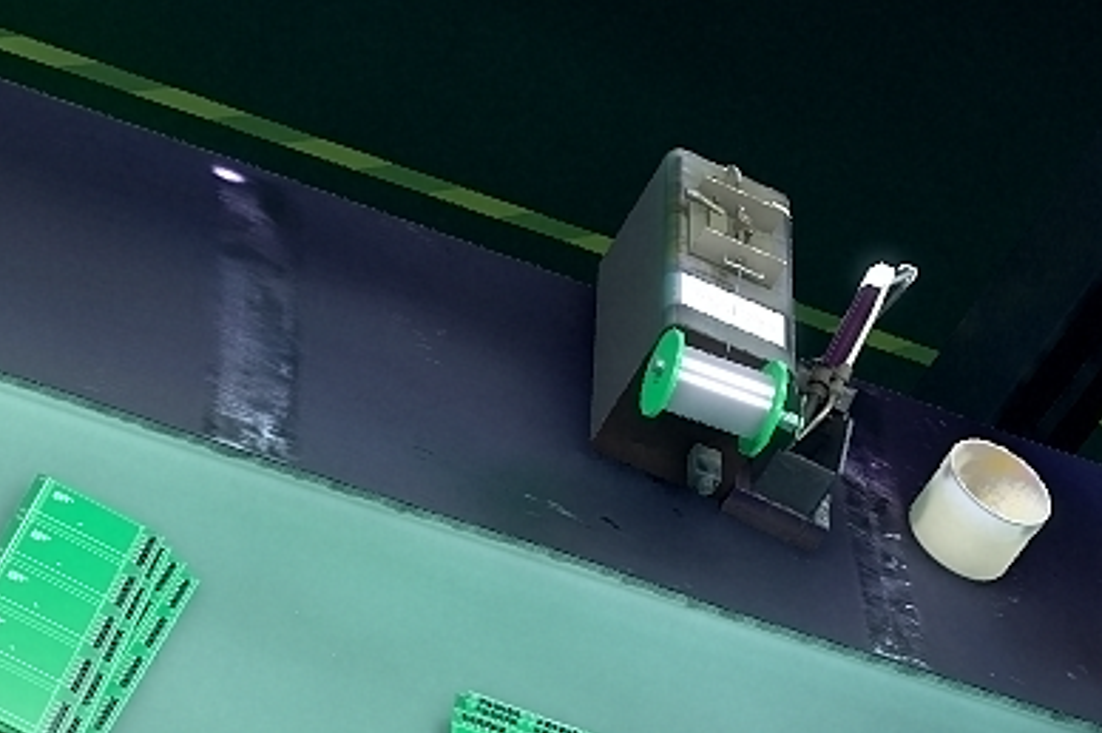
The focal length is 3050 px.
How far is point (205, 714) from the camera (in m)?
1.705
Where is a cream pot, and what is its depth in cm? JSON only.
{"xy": [1004, 512], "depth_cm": 221.6}
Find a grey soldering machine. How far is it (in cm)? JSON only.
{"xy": [722, 376], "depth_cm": 194.3}
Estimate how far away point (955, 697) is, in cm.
207.4
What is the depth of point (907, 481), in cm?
222.0
